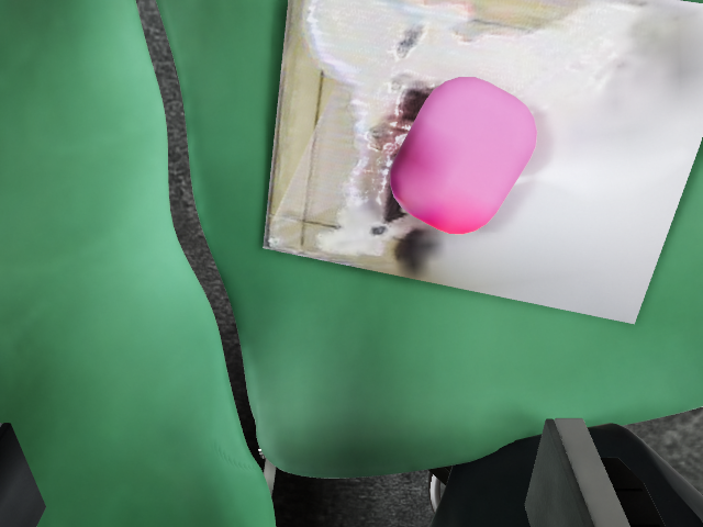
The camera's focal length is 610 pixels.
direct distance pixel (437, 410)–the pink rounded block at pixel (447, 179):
0.205 m
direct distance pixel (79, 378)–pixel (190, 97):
0.218 m
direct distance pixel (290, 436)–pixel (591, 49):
0.375 m
